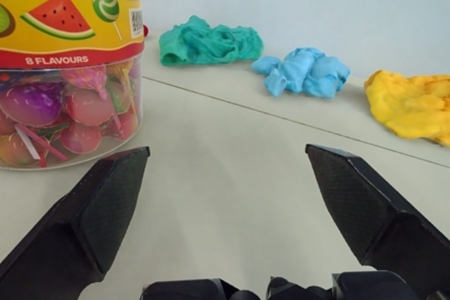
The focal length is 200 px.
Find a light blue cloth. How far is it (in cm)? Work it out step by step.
Location: (290, 74)
Edge pixels: (255, 70), (349, 74)
Span in pixels = sqrt((349 - 255)**2 + (74 - 70)**2) = 94 px
True span ~ 19.3 cm
Distance from the camera = focal length * true span / span in pixels = 200 * 19.3 / 94 = 41.1 cm
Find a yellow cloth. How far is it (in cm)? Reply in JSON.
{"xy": [412, 101], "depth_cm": 31.2}
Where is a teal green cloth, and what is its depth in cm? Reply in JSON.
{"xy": [196, 47], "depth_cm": 41.7}
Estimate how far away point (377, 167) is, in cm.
22.5
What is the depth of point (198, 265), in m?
0.11
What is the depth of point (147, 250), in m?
0.12
